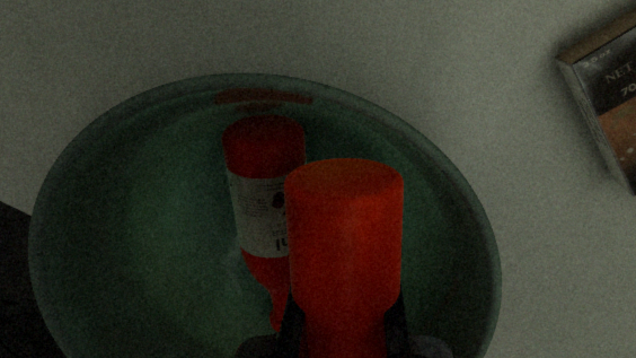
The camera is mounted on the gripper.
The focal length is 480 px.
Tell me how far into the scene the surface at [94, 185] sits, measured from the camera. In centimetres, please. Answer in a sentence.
In camera coordinates, the surface at [94, 185] has a depth of 17.6 centimetres.

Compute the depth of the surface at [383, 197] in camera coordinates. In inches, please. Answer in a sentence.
Seen from the camera, the surface at [383, 197] lies at a depth of 5.0 inches.

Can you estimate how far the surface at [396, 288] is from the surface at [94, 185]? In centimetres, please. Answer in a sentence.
In the real scene, the surface at [94, 185] and the surface at [396, 288] are separated by 11.2 centimetres, point to point.

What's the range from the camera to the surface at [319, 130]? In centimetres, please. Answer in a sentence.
From the viewpoint of this photo, the surface at [319, 130] is 21.5 centimetres away.

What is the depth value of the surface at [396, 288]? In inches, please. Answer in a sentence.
Along the camera's viewing axis, the surface at [396, 288] is 5.7 inches out.

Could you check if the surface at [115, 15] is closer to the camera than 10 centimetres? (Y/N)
N

